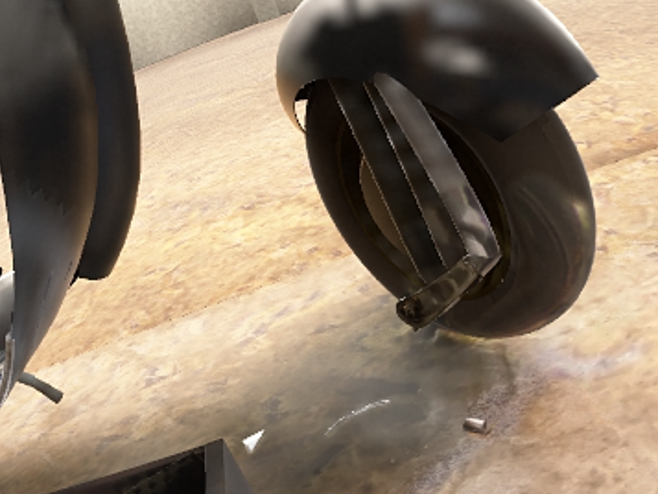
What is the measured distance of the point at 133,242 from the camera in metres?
1.528

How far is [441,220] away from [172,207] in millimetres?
1235

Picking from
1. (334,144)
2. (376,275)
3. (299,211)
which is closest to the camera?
(334,144)

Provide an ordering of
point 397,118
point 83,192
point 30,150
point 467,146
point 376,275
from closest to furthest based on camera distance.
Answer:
point 30,150 < point 83,192 < point 397,118 < point 467,146 < point 376,275

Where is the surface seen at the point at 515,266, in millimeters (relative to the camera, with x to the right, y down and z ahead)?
(198, 18, 630)

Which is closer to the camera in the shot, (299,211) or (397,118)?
(397,118)

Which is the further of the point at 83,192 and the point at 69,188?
the point at 83,192

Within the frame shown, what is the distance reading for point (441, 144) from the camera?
53.7 centimetres

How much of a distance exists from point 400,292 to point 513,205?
28.0 cm

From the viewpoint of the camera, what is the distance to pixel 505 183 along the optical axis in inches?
22.60

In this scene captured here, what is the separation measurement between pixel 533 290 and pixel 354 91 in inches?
10.89

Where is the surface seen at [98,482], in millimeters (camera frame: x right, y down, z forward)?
(-254, 258, 604)

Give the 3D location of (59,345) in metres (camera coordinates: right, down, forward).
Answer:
(-0.547, 0.194, 1.146)

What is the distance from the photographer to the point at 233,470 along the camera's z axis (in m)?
0.605

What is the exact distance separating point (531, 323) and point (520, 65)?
0.990ft

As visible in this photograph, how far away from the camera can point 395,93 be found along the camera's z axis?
0.553 metres

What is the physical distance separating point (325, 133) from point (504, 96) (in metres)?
0.304

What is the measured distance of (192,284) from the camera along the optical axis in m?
1.198

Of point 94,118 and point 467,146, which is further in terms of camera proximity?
point 467,146

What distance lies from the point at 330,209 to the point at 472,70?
14.91 inches

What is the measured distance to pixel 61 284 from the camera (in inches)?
20.13

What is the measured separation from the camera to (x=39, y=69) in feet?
1.381

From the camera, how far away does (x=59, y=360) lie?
3.578 ft
